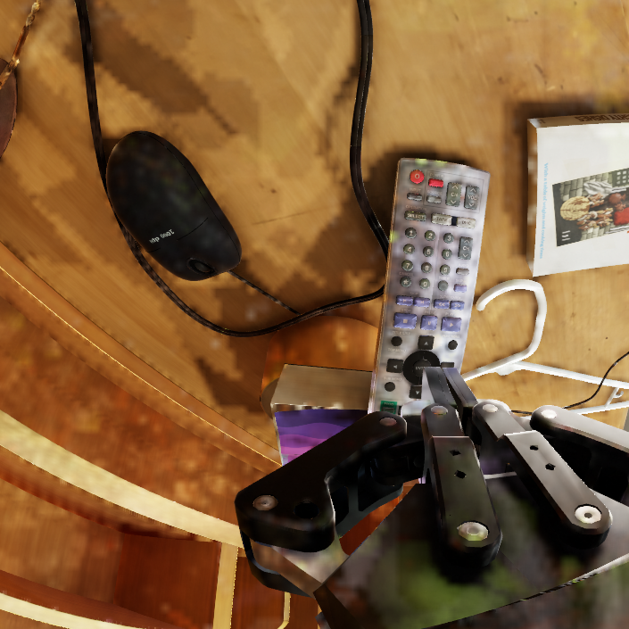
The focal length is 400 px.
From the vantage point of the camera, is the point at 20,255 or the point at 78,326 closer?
the point at 20,255

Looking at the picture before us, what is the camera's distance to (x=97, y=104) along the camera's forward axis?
0.186 m

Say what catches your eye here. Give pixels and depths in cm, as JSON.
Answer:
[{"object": "remote", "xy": [452, 212], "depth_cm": 19.8}, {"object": "white plastic hanger", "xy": [514, 365], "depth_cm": 32.5}, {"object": "black computer mouse", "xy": [138, 169], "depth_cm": 19.4}]

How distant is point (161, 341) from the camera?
0.350 meters

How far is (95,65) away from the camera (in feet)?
0.555

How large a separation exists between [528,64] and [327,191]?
0.132 metres

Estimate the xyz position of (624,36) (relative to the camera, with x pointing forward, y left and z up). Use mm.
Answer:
(124, -152, 145)

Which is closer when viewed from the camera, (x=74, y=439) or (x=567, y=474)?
(x=567, y=474)

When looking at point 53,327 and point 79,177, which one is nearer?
point 79,177

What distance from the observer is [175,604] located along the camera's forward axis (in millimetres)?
245

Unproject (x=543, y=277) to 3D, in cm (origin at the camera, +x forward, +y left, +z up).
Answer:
(25.5, -16.4, 2.7)

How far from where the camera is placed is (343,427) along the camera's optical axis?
27.3cm

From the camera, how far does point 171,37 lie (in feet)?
0.526

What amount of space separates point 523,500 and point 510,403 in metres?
0.357

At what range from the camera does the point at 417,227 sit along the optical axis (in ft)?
0.661

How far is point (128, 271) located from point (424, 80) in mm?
243

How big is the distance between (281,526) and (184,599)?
0.261m

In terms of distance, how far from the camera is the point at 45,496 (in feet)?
0.817
